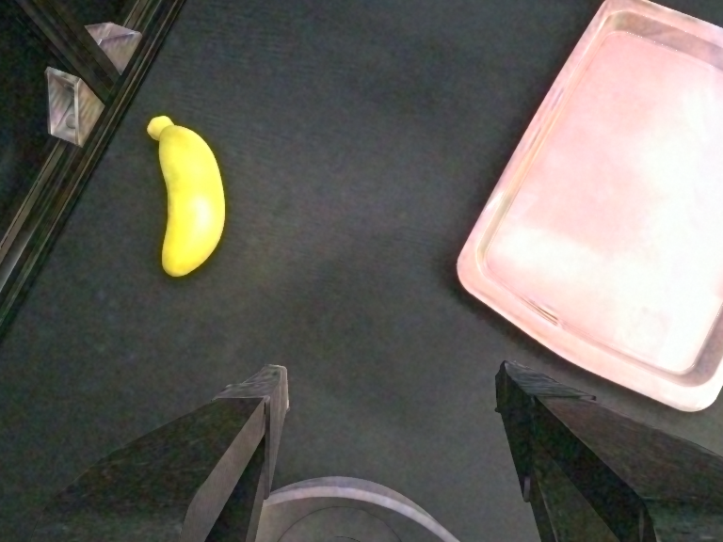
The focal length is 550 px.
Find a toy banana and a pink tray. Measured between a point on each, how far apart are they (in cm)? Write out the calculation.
Toy banana: pixel (186, 172), depth ≈ 28.7 cm
Pink tray: pixel (631, 133), depth ≈ 32.4 cm
Gap in the image plane ≈ 25.4 cm
Depth gap = 32.4 - 28.7 = 3.7 cm
Straight-line distance = √(gap in the image plane² + depth gap²) = √(25.4² + 3.7²) = 25.7 cm
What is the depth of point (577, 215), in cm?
31.2
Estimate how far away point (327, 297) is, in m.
0.30
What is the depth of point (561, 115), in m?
0.33
